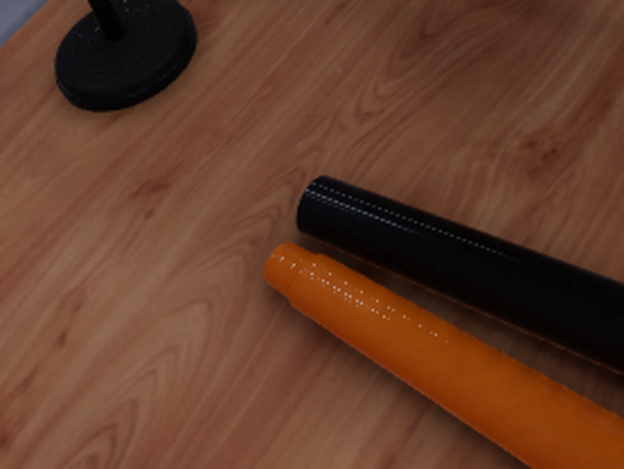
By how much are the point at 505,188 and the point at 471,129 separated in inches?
1.76

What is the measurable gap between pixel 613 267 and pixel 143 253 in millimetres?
245

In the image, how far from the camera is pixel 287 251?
14.44 inches

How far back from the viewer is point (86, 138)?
18.99 inches

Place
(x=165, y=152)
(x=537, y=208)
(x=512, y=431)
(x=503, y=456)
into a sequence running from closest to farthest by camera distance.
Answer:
1. (x=512, y=431)
2. (x=503, y=456)
3. (x=537, y=208)
4. (x=165, y=152)

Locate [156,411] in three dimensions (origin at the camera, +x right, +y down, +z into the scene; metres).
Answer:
(-0.082, 0.093, 0.359)

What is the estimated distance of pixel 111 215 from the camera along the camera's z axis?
0.438 metres

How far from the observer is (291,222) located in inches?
16.17

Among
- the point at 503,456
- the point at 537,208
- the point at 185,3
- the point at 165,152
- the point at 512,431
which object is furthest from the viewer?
the point at 185,3

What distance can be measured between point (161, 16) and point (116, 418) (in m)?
0.301

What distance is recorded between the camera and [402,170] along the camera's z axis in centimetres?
41.8

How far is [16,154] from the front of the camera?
19.20 inches

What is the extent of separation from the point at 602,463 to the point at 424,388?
0.226ft

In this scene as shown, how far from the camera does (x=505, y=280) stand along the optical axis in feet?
1.075

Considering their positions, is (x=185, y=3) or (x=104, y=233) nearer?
(x=104, y=233)

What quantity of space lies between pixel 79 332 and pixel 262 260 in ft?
0.378

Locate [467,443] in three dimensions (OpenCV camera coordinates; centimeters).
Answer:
(6.4, 9.1, 33.0)

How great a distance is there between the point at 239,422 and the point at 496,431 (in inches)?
4.64

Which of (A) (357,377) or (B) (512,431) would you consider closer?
(B) (512,431)

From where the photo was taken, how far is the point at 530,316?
325mm

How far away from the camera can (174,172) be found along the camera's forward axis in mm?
449

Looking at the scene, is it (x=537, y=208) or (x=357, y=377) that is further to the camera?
(x=537, y=208)

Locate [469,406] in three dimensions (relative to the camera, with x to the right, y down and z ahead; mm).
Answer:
(61, 70, 307)
